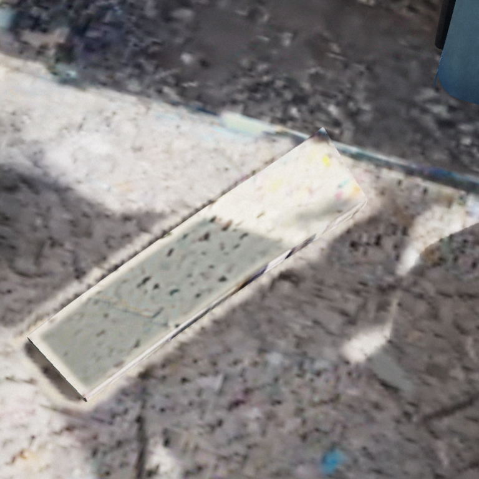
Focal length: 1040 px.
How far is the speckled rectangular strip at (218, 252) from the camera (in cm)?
139.4
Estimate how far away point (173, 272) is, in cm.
136.2
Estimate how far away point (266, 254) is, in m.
1.373
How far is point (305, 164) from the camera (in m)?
1.429
